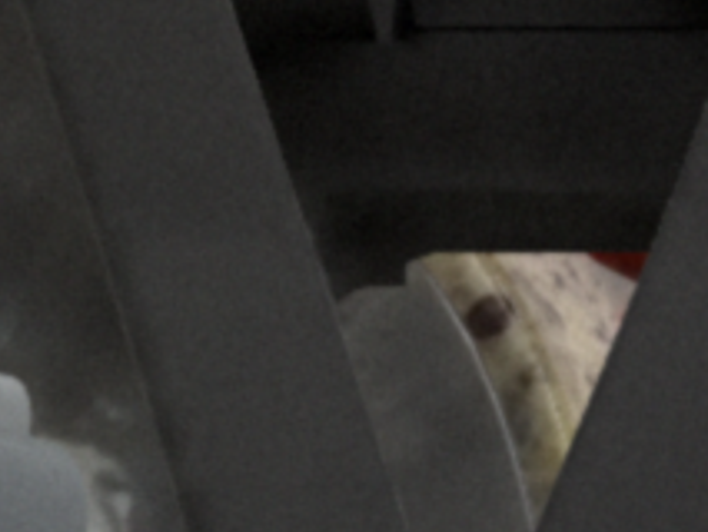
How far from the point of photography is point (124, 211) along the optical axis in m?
0.096

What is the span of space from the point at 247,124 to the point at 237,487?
0.058ft

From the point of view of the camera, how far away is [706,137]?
9.2 centimetres

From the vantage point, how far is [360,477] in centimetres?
9.1

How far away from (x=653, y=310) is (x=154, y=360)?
24 mm

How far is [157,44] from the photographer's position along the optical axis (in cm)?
9.7

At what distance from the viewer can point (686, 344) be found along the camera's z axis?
90mm

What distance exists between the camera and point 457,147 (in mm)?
150

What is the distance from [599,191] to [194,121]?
0.188ft

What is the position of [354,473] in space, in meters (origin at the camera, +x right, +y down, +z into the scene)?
(0.000, 0.010, 0.091)

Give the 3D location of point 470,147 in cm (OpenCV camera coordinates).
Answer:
(0.9, -0.9, 15.0)

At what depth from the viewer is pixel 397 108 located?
153 mm

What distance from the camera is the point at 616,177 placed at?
14.7 centimetres

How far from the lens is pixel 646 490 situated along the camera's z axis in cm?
8.9

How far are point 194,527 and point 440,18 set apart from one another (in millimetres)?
73

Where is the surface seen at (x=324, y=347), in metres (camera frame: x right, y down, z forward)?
(-0.001, 0.004, 0.093)

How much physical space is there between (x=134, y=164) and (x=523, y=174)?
0.057 metres
